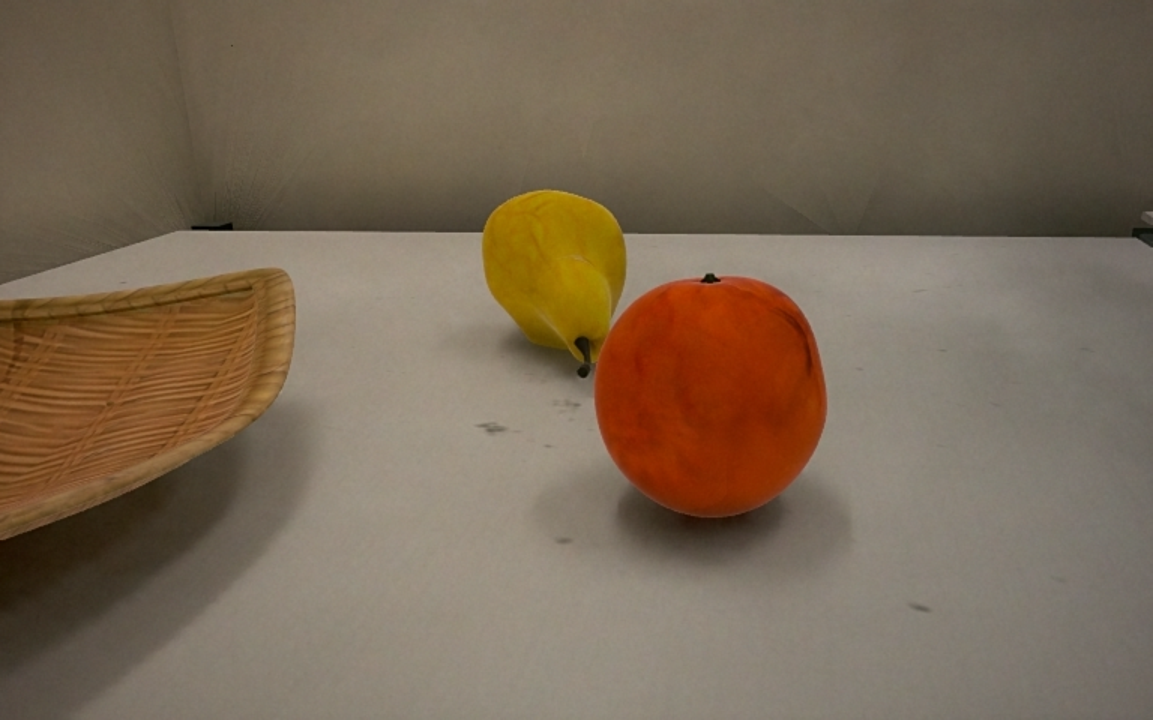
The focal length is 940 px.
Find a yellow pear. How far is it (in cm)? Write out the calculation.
Position in the image: (566, 239)
Edges: (527, 337), (575, 195)
Apparent span = sqrt((575 - 527)**2 + (337 - 195)**2) = 150 px
Real span ~ 6.9 cm
Distance from the camera = focal length * real span / apparent span = 940 * 6.9 / 150 = 43.2 cm
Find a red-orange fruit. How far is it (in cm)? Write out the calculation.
Position in the image: (713, 369)
Edges: (683, 279), (737, 514)
Apparent span = sqrt((737 - 683)**2 + (514 - 279)**2) = 241 px
Real span ~ 6.6 cm
Distance from the camera = focal length * real span / apparent span = 940 * 6.6 / 241 = 25.7 cm
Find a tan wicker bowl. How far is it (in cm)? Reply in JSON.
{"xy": [119, 431], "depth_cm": 30.5}
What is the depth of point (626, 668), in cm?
20.9
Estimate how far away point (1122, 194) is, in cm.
63.1
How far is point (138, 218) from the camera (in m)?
0.755
